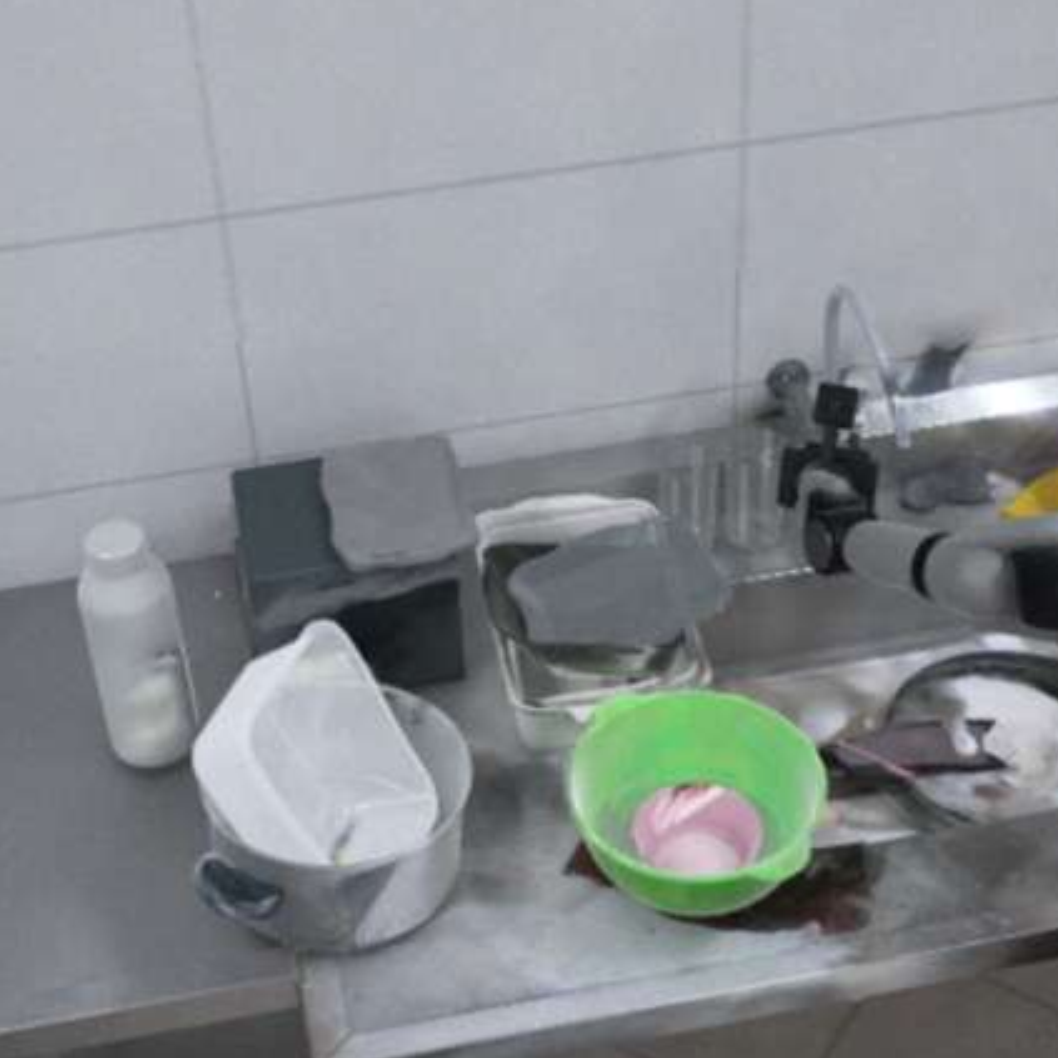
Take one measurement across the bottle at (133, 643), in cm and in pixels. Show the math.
Physical size ≈ 9.3 cm
Endpoints: (90, 653), (182, 633)
Apparent size = √((182 - 90)² + (653 - 633)²) = 94 px
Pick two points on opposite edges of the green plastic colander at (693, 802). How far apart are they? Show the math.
Physical size ≈ 24.1 cm
Endpoints: (568, 802), (824, 802)
Apparent size = 824 - 568 = 256 px
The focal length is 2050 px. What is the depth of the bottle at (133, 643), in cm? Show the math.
Depth = focal length × physical size / apparent size = 2050 × 9.3 / 94 = 202.8 cm
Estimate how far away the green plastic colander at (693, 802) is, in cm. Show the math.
Depth = focal length × physical size / apparent size = 2050 × 24.1 / 256 = 193.0 cm
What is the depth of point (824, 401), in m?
2.110
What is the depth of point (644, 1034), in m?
1.896
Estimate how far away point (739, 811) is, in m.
2.009
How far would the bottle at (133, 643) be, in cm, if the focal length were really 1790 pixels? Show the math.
Depth = focal length × physical size / apparent size = 1790 × 9.3 / 94 = 177.1 cm
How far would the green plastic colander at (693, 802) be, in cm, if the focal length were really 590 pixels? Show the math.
Depth = focal length × physical size / apparent size = 590 × 24.1 / 256 = 55.5 cm
